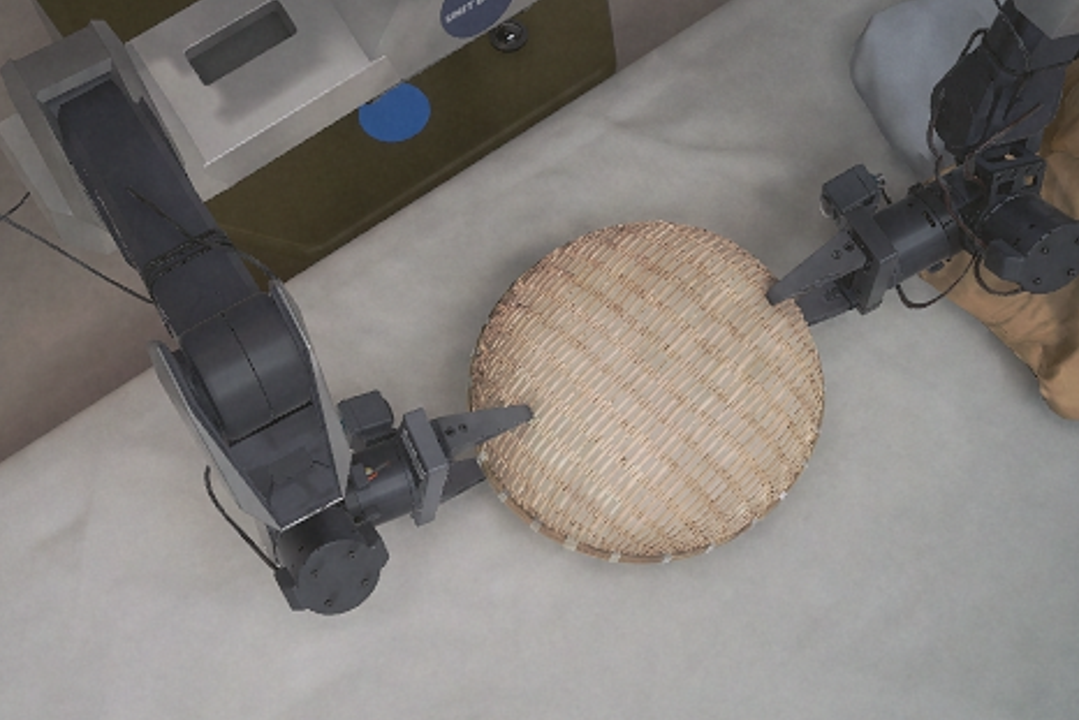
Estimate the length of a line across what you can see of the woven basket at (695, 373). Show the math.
Physical span ≈ 25.6 cm
Edges: (529, 268), (759, 521)
Span in pixels = √((759 − 529)² + (521 − 268)²) = 342 px
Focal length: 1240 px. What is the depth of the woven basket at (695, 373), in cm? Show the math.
Distance = focal length × physical span / span in pixels = 1240 × 25.6 / 342 = 92.8 cm
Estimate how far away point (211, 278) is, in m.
0.692
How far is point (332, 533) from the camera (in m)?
0.818
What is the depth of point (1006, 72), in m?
0.844
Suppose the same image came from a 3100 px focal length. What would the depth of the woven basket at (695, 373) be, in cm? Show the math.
Distance = focal length × physical span / span in pixels = 3100 × 25.6 / 342 = 232.0 cm
